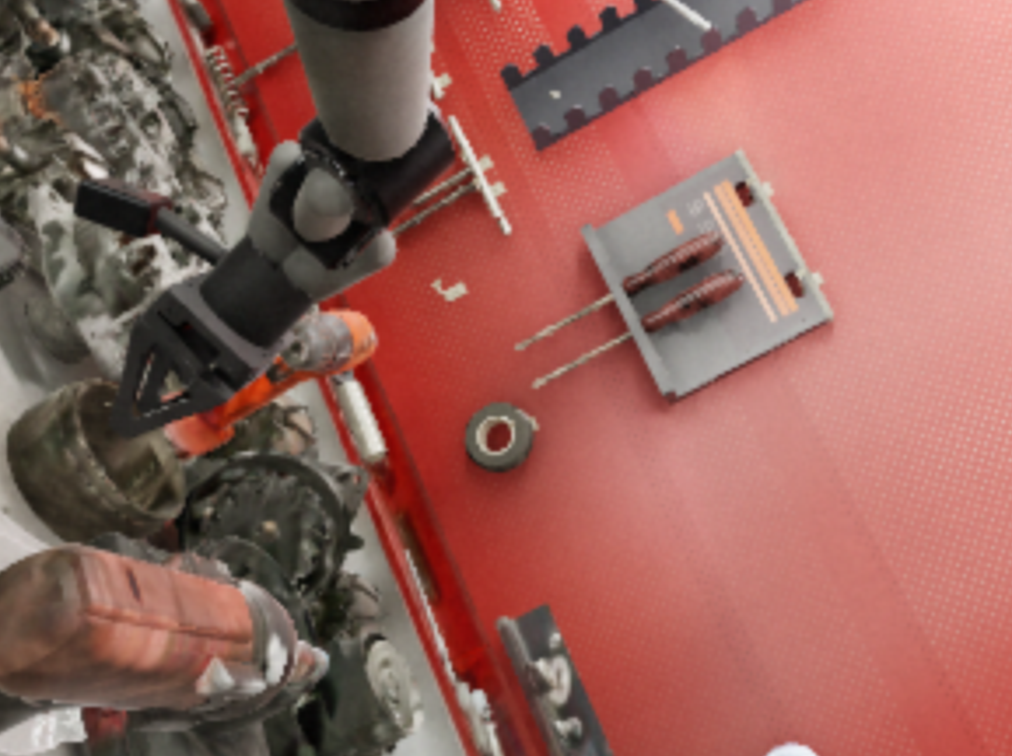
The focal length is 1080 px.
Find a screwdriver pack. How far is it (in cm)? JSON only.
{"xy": [695, 355], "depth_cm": 96.9}
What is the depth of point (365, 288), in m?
1.076
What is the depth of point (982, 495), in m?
0.903
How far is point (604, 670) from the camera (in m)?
0.951
